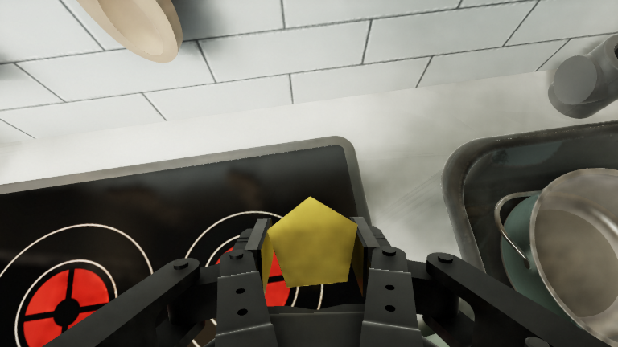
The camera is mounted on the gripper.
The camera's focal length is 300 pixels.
on the wrist cam picture how far up or down is the faucet seen at x=584, y=74 from where the fingers aim
No need to be exact. Answer: Around 3 inches up, I think.
Give the depth of the faucet seen at x=584, y=74 relative to the camera. No need to be exact. Answer: Approximately 8 inches.
L/R offset to the faucet seen at x=584, y=74 from the tips? No need to be exact. Answer: 7 inches right to line up with the faucet seen at x=584, y=74.
